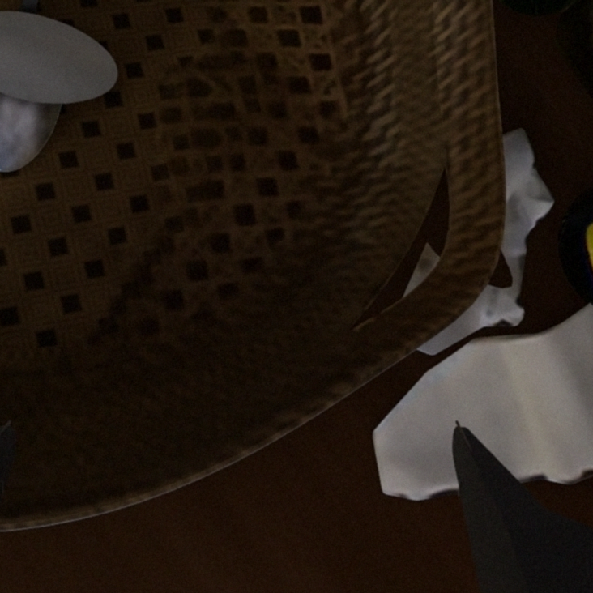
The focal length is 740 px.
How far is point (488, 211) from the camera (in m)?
0.340
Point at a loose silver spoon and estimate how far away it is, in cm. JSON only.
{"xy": [17, 54], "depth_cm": 32.2}
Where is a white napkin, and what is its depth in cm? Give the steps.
Position in the image: (508, 394)
Endpoints: (479, 337), (523, 482)
Apparent size = √((523 - 479)² + (482 - 337)²) = 152 px
True size ≈ 7.5 cm
Distance = focal length · true size / apparent size = 740 · 7.5 / 152 = 36.5 cm
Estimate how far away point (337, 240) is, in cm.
35.5
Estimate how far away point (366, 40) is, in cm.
38.7
